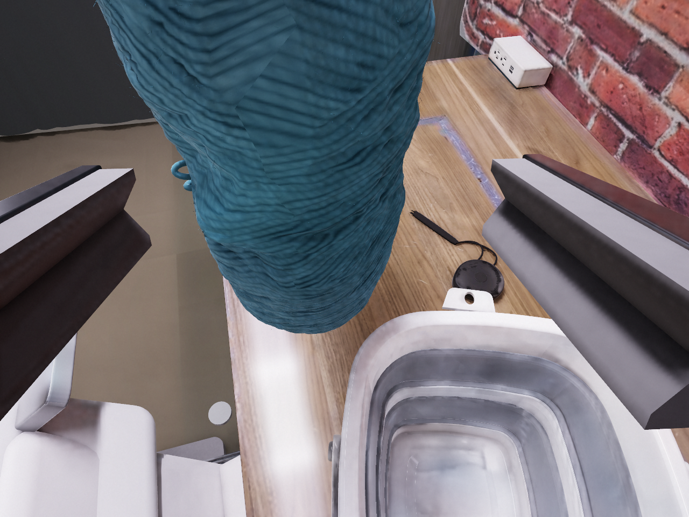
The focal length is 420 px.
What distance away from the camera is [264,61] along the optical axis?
114mm

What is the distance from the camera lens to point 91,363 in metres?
1.454

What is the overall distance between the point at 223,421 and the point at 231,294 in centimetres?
56.6

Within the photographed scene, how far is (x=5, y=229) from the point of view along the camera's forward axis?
0.064 meters

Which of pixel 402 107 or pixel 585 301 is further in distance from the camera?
pixel 402 107

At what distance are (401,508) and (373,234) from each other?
37.2 centimetres

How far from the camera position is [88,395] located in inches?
54.70

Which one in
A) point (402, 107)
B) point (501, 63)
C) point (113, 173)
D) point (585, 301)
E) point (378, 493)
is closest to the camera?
point (585, 301)

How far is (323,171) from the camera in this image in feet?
0.485

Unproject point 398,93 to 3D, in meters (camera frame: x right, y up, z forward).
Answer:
(0.019, 0.057, 0.147)

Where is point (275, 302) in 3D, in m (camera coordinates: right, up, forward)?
(-0.037, -0.024, 0.228)

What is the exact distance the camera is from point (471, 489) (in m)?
0.459

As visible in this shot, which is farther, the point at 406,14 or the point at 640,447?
the point at 640,447

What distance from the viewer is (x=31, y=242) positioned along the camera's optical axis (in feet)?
0.205

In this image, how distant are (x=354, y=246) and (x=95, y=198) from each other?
128 mm

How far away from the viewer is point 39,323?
0.217 ft

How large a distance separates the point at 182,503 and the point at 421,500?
490 mm
